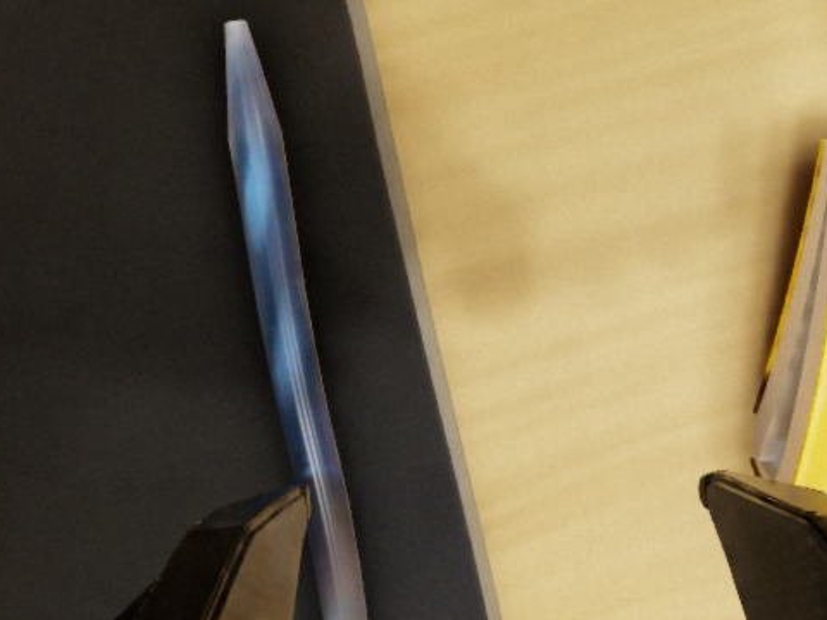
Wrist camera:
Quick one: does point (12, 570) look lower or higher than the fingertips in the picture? In the picture, point (12, 570) appears lower than the fingertips.
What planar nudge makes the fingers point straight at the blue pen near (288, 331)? 3.9 cm left and 1.1 cm up, then it's aligned.
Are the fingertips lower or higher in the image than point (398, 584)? In the image, the fingertips appear higher than point (398, 584).
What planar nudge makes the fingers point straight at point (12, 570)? 10.0 cm left and 4.2 cm down, then it's aligned.
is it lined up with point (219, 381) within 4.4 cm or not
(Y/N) N.
